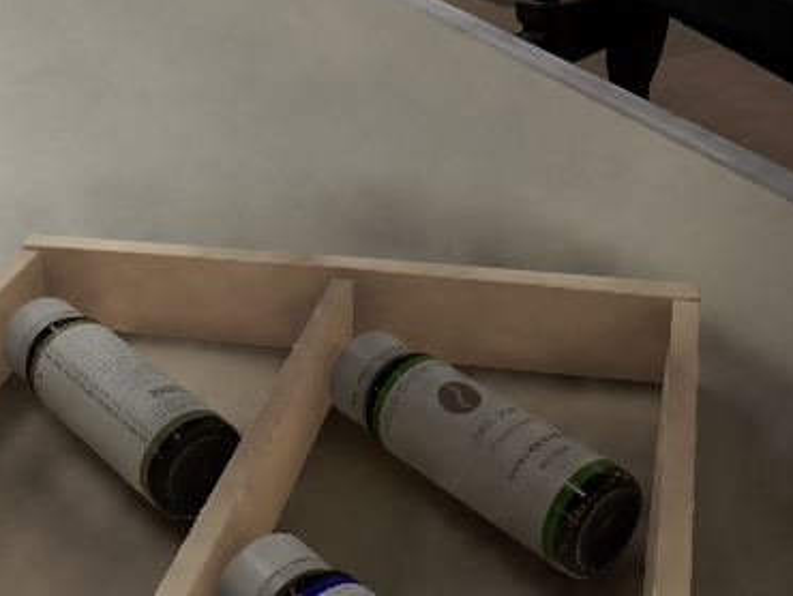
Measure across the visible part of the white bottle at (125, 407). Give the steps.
Actual size ≈ 2.4 cm
Edge pixels: (92, 450), (158, 367)
Size in pixels = √((158 − 92)² + (450 − 367)²) = 106 px
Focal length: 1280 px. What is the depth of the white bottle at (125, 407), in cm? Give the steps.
Distance from the camera = focal length × actual size ÷ size in pixels = 1280 × 2.4 ÷ 106 = 29.0 cm
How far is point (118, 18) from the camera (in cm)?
61.5
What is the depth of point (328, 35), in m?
0.576
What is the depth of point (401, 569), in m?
0.266
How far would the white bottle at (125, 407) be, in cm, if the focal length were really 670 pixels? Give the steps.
Distance from the camera = focal length × actual size ÷ size in pixels = 670 × 2.4 ÷ 106 = 15.2 cm
